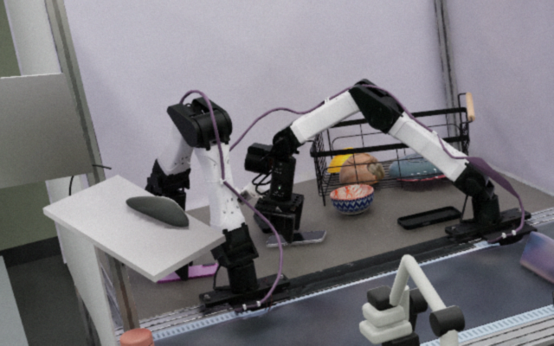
Query: Assess if pixel (510,301) is at a larger distance from the camera than the black wire basket at (316,154). Format: JSON
Result: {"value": false}
Query: 1 m — is pixel (155,314) closer than that to the camera? Format: JSON
Result: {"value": false}
Query: Using depth, how far is the black phone case at (434,218) from the black wire basket at (316,154)? Report lengths in metres. Format: JSON
Result: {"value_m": 0.38}
Query: From the camera's viewpoint, is pixel (235,205) closer in than pixel (181,35)? Format: JSON
Result: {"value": true}
Query: does the black phone case at (434,218) sit further than 7 m away from the lens
Format: JSON
Result: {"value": false}
Query: How far back from the lens is pixel (372,114)? Report lengths in metres. Format: JSON
Result: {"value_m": 2.61}
